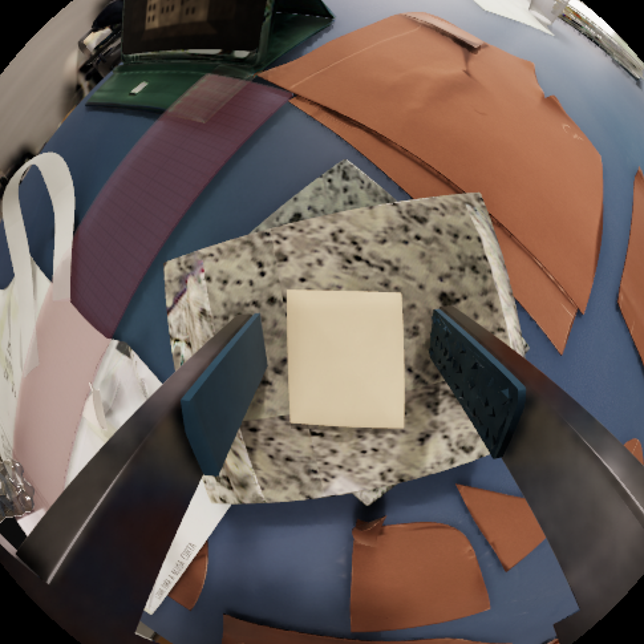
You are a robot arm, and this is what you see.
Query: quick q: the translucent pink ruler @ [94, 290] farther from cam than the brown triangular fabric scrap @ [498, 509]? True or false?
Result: True
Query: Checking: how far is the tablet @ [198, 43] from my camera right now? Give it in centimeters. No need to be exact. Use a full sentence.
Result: The distance from the camera to the tablet @ [198, 43] is 15 centimeters.
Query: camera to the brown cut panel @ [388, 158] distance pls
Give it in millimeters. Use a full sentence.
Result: The camera sees the brown cut panel @ [388, 158] at a depth of 151 millimeters.
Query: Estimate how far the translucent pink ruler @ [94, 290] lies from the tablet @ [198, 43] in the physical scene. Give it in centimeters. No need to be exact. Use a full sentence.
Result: distance from the tablet @ [198, 43] to the translucent pink ruler @ [94, 290] is roughly 24 centimeters
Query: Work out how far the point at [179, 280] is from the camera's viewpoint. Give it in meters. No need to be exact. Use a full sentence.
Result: In camera coordinates, the point at [179, 280] has a depth of 0.11 meters.
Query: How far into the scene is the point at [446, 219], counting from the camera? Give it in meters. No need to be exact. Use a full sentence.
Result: From where the picture was taken, the point at [446, 219] is about 0.10 meters away.
